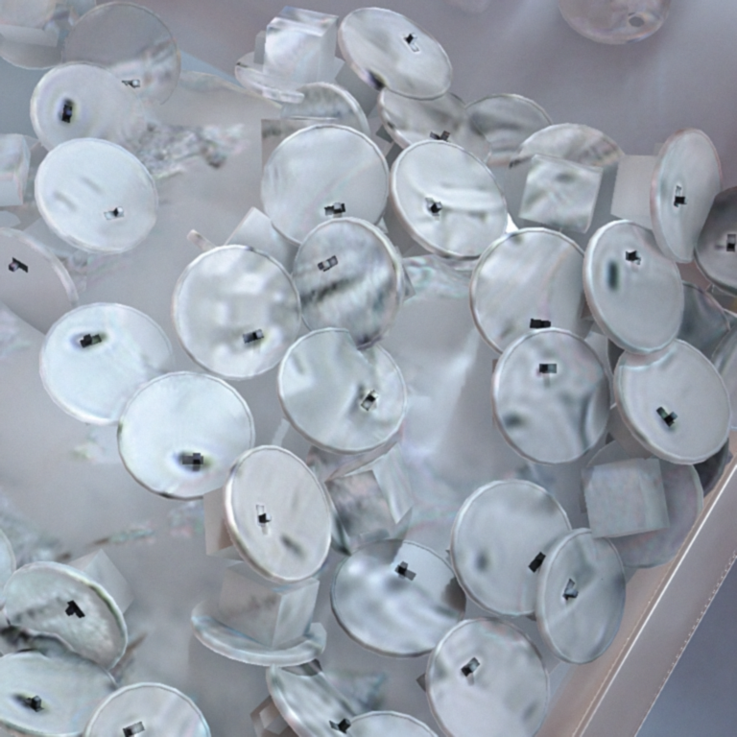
- Quick sanity check: point (667, 258) more than 100 cm out from the camera? Answer yes or no.
- no
- What distance is the round white disc at (420, 601) from the camera at? Reply in plain English.
- The round white disc at (420, 601) has a depth from the camera of 52.7 cm.
- distance from point (597, 306) to the round white disc at (420, 601)? Reply in plain English.
- The distance of point (597, 306) from the round white disc at (420, 601) is about 8.2 cm.
- I need to know: is point (335, 408) over 99 cm from the camera? Answer yes or no.
- no
- I need to know if point (719, 437) is closer than 30 cm to the camera. Answer yes or no.
- no
- Find out if point (597, 306) is farther than 30 cm from the camera
Answer yes or no.
- yes
- Say the depth of point (615, 178). Reply in plain English.
- The camera is separated from point (615, 178) by 55.2 cm.
- Could you estimate how far point (280, 539) is from the camera? Reply in plain English.
- Point (280, 539) appears at a camera distance of 51.0 cm.
